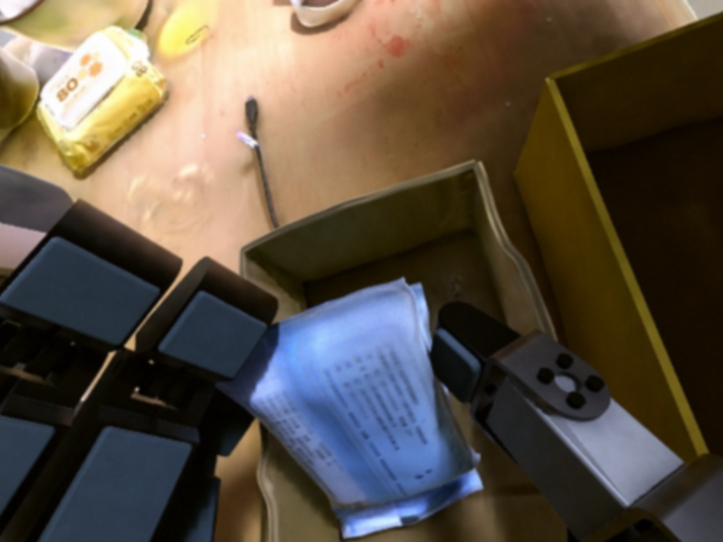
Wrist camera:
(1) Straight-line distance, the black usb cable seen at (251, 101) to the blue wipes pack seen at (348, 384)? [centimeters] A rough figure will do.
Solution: 29 cm.
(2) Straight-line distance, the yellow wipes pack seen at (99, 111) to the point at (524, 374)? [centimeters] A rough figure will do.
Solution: 43 cm.
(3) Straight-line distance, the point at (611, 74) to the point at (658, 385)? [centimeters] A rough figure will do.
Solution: 13 cm.
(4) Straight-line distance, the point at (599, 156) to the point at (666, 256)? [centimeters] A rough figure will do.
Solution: 7 cm.
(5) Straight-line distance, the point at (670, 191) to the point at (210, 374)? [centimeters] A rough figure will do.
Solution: 25 cm.
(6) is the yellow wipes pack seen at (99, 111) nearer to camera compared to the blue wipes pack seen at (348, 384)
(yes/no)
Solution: No.
